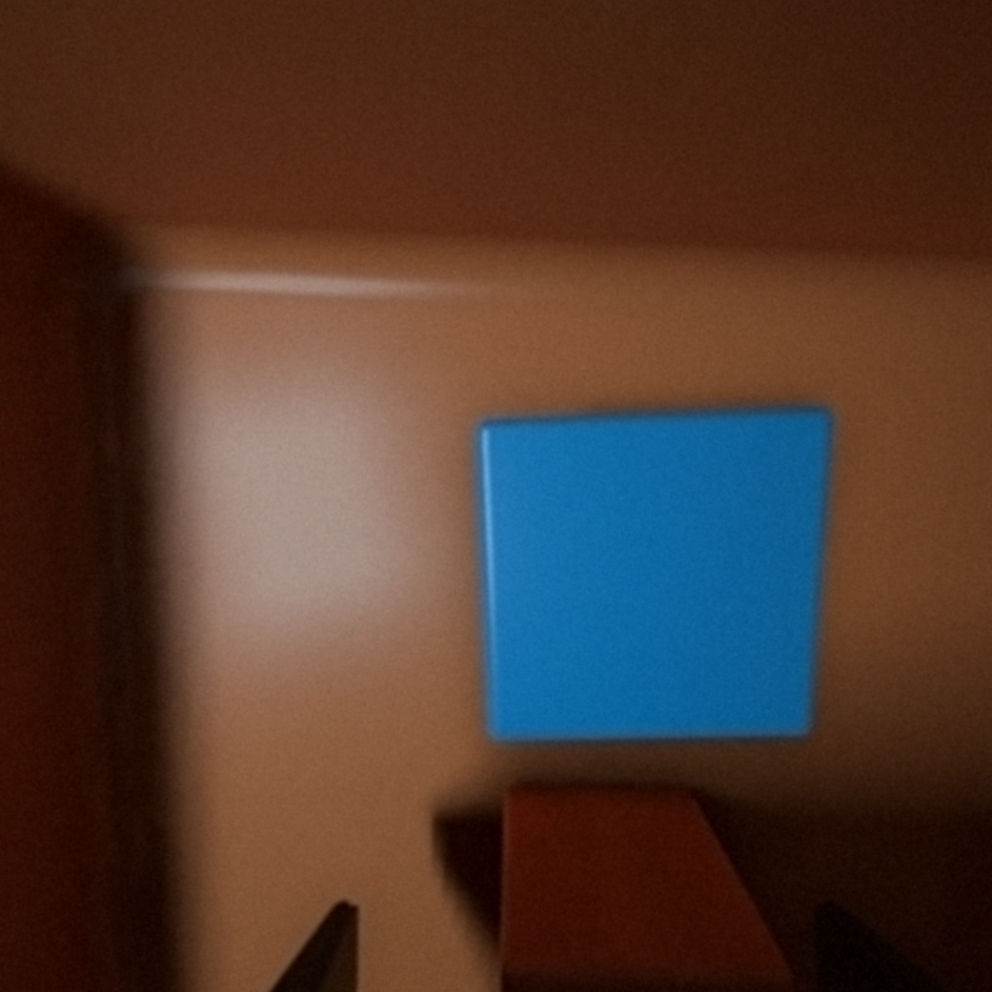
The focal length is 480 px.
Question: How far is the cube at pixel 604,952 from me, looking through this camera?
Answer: 50 millimeters

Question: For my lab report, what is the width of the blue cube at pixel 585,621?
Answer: 29 millimeters

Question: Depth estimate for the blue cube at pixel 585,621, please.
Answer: 43 millimeters

